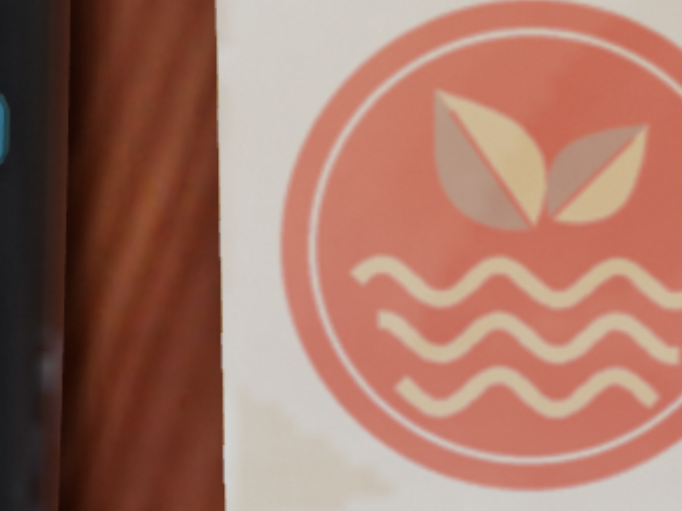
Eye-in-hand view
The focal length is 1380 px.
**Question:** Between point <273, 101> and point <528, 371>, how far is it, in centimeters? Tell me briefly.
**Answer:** The estimated distance from point <273, 101> to point <528, 371> is 3.3 centimeters.

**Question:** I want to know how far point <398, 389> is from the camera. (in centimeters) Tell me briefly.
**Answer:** The camera sees point <398, 389> at a depth of 12.5 centimeters.

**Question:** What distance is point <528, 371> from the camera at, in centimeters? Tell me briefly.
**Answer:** Looking through the camera, point <528, 371> is about 12.3 centimeters away.

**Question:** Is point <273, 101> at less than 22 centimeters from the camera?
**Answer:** Yep

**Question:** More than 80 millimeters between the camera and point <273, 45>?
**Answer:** Yep

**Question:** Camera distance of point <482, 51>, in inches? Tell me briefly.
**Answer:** From where the picture was taken, point <482, 51> is about 4.7 inches away.

